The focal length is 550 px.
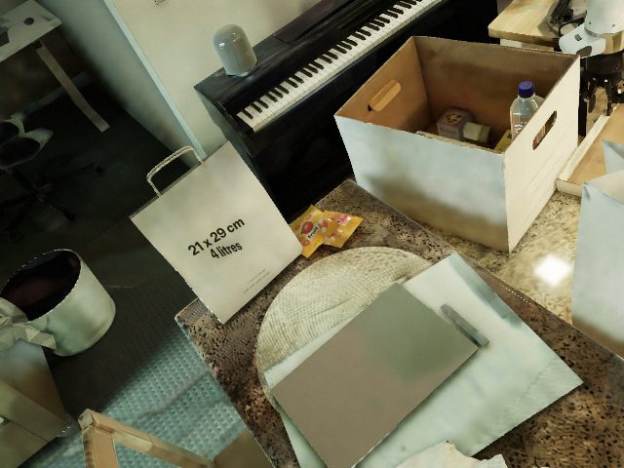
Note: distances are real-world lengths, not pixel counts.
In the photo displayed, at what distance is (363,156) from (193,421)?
54.01 inches

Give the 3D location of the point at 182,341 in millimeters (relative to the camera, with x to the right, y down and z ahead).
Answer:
(-560, 467, 2372)

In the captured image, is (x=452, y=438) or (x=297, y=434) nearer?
(x=452, y=438)

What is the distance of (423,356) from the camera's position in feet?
2.917

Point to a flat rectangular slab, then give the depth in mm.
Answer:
(400, 331), 933 mm

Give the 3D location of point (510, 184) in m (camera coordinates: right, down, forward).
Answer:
(0.364, -0.090, 1.004)

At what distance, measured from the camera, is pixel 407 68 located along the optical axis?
1.314m

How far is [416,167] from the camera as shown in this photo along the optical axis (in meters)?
1.121

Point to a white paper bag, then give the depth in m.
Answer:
[218,217], 1.001 m

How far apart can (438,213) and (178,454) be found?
0.732 m

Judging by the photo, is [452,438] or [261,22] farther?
[261,22]

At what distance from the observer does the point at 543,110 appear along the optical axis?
3.304ft

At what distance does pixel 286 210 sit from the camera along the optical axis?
8.458 ft

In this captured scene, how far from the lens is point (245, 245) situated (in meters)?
1.052

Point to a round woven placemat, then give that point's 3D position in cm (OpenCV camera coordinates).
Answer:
(288, 318), at (-4.6, 16.1, 104.5)

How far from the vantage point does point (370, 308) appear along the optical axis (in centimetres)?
98.2

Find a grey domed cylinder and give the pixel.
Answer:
(230, 46)

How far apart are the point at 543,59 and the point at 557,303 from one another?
1.623 ft

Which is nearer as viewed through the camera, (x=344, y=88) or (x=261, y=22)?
(x=344, y=88)

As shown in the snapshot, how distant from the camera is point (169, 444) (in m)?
1.099

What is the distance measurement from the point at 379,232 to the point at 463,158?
22.4 centimetres

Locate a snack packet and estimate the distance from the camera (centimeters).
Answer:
(313,220), 115.2 centimeters
